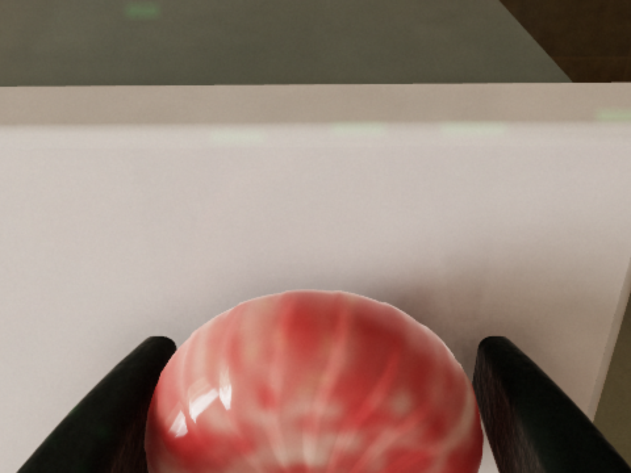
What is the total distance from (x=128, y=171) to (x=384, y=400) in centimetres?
5.4

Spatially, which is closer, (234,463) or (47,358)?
(234,463)

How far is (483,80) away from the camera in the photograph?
14.1 centimetres

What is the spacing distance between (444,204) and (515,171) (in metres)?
0.012

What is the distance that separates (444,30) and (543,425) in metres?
0.106

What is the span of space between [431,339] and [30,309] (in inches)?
2.83

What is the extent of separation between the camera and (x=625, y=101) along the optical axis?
11.7 centimetres

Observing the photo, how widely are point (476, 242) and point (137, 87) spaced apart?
6.5 cm

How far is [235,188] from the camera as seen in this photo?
4.47 inches

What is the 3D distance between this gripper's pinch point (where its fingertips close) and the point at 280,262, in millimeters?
21

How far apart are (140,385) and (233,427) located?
0.019 m

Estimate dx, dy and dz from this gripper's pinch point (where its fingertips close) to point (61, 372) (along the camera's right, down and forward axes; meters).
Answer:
(-0.048, 0.002, 0.017)

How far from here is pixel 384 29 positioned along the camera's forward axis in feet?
0.565

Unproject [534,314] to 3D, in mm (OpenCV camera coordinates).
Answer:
(40, 14, 128)

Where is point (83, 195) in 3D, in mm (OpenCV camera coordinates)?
(-37, -7, 114)

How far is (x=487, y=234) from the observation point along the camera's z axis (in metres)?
0.118

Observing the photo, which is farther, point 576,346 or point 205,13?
point 205,13

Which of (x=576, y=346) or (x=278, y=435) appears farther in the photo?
(x=576, y=346)

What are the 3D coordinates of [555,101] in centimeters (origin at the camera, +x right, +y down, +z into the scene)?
(4.0, -2.2, 11.7)

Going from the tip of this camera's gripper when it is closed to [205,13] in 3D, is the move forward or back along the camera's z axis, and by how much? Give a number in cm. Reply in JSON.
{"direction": "forward", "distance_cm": 6.8}

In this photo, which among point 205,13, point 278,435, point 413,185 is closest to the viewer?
point 278,435

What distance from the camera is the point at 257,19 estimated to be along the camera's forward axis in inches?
7.11

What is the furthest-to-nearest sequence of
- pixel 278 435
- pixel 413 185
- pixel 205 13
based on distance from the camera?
pixel 205 13, pixel 413 185, pixel 278 435

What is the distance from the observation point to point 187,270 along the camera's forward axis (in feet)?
0.400

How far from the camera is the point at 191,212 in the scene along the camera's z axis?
0.116 metres

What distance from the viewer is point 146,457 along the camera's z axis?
0.107 meters

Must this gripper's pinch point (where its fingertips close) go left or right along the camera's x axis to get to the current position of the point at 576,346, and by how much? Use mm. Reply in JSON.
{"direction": "right", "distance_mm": 49}
